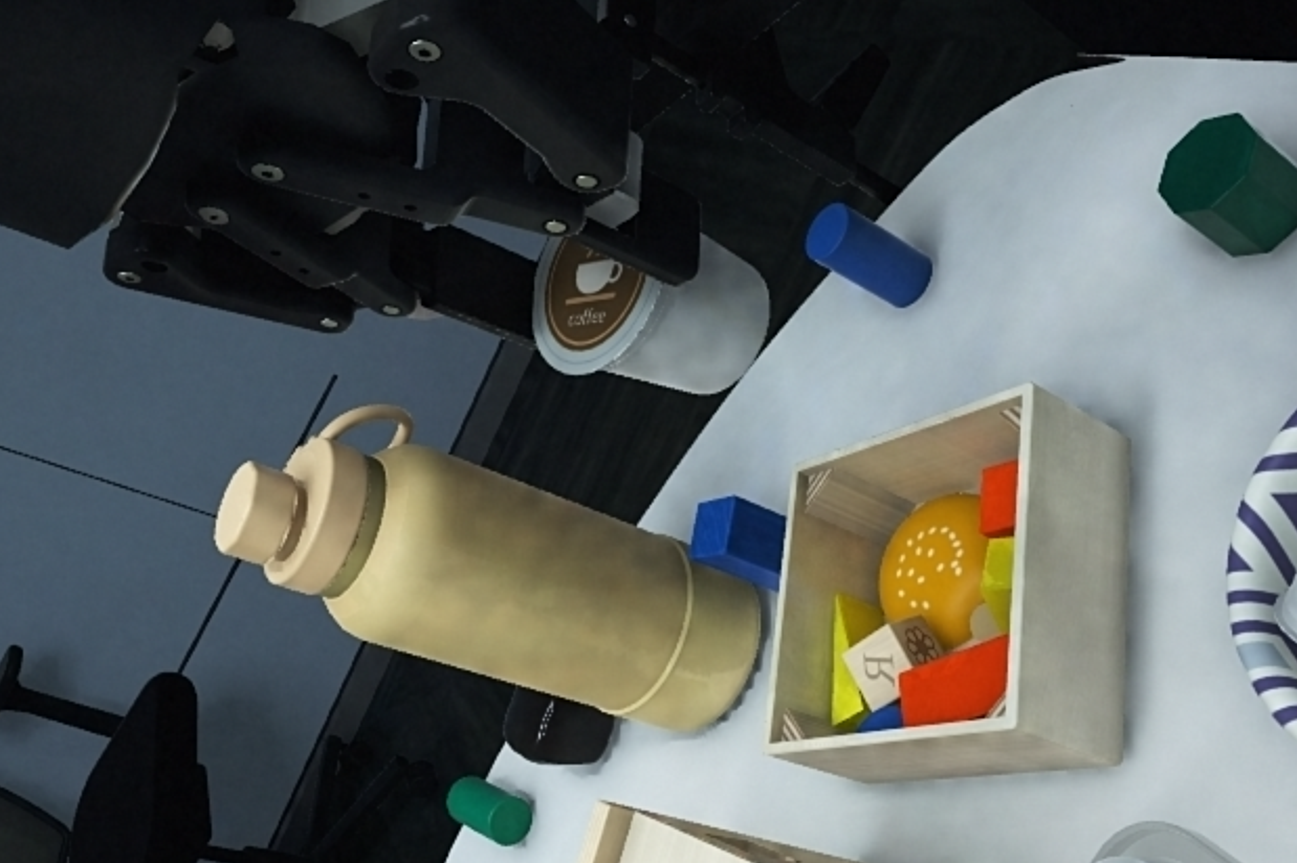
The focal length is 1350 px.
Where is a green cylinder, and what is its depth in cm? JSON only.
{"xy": [466, 807], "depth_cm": 81.6}
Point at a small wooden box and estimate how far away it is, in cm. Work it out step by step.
Pixel: (1090, 501)
Opposite edges: (942, 779), (952, 408)
Size in pixels = sqrt((952 - 942)^2 + (779 - 408)^2) = 371 px
True size ≈ 14.7 cm
Distance = focal length * true size / size in pixels = 1350 * 14.7 / 371 = 53.5 cm
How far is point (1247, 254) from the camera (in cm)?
51.0
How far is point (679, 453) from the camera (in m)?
2.193
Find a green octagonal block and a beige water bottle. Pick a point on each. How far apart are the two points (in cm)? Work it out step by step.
Green octagonal block: at (1268, 189), depth ≈ 48.2 cm
Beige water bottle: at (621, 631), depth ≈ 63.1 cm
Gap in the image plane ≈ 28.6 cm
Depth gap = 63.1 - 48.2 = 14.9 cm
Distance = sqrt(gap in the image plane^2 + depth gap^2) = sqrt(28.6^2 + 14.9^2) = 32.2 cm
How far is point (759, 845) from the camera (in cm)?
51.9
